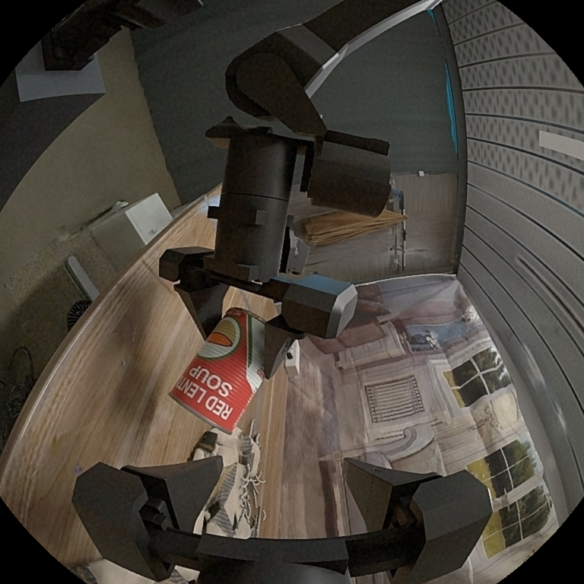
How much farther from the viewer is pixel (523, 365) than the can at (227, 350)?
93.5 centimeters

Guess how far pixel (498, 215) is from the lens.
127.6 centimeters

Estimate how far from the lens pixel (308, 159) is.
16.5 centimeters

